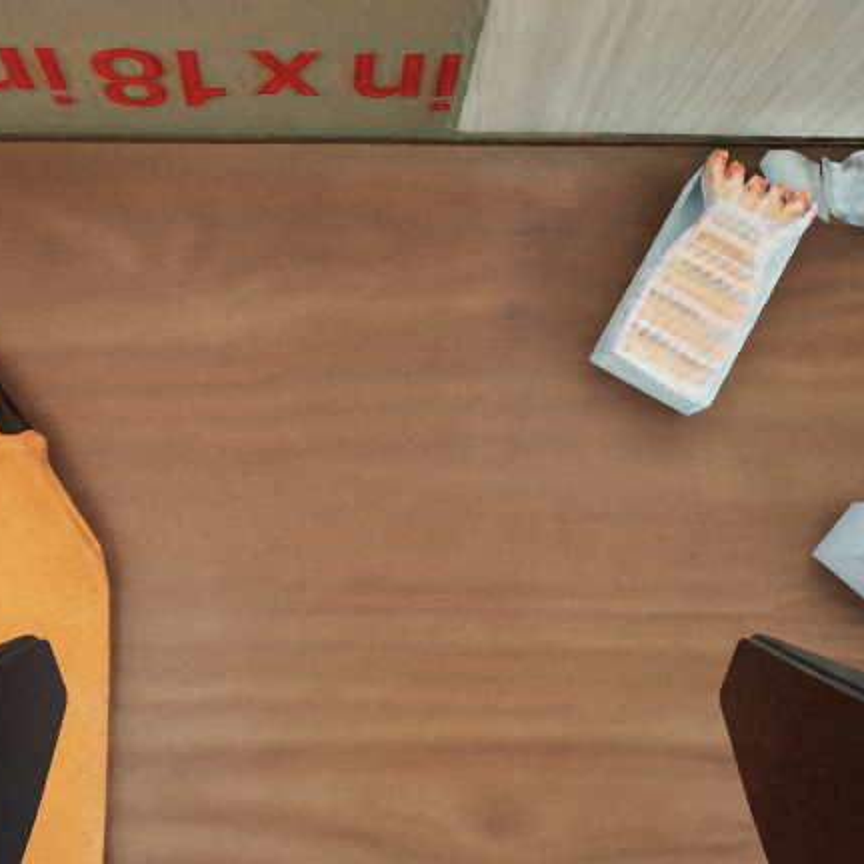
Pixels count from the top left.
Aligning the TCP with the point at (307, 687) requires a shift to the left.
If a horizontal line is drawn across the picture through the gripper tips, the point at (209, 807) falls below it.
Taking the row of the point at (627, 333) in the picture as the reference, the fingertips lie below it.
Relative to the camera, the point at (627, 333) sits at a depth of 0.301 m.
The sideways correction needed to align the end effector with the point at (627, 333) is 0.070 m to the right.
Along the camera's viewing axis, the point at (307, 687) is 0.318 m out.
